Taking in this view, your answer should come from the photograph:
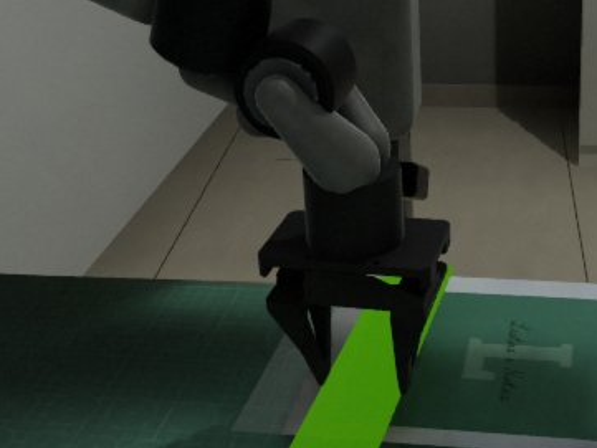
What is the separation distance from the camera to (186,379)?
0.775 m

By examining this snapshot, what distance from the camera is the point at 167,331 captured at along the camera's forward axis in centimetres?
83.4

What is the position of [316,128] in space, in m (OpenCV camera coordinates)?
(0.010, -0.051, 0.608)

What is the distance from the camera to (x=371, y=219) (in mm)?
635

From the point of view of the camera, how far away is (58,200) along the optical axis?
2.484 meters

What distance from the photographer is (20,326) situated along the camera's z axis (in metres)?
0.857

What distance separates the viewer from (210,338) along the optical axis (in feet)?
2.693

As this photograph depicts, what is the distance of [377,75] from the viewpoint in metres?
1.014

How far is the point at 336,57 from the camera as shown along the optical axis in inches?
24.49

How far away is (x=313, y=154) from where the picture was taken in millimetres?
614
